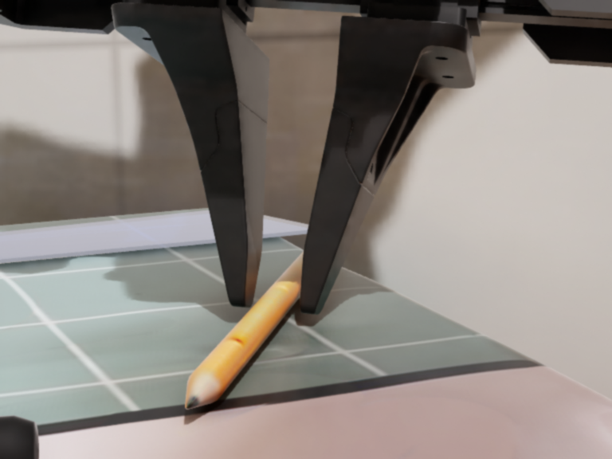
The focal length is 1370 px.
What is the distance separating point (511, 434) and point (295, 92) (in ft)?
1.062

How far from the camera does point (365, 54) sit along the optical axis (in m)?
0.323

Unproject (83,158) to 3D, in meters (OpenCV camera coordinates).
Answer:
(-0.088, -0.028, 0.541)

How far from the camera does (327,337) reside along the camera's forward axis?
33.3cm

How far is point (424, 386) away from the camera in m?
0.293

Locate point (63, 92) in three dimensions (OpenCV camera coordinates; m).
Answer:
(-0.094, -0.053, 0.533)

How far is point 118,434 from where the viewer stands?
0.266m

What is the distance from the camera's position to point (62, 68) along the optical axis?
532 mm

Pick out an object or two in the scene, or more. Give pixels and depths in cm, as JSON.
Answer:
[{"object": "yellow pencil", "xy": [249, 337], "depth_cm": 30.8}]

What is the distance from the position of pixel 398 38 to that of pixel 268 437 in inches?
4.13

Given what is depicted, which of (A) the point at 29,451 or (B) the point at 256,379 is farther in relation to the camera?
(B) the point at 256,379

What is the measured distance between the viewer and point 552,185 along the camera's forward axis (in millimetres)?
621

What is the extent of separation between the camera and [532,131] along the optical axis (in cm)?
61.3

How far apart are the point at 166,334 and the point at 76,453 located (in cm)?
8.4

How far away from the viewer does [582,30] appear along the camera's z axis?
1.193ft

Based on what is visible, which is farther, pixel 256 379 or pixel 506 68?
pixel 506 68

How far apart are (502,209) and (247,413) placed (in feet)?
1.162

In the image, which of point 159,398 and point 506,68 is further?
point 506,68
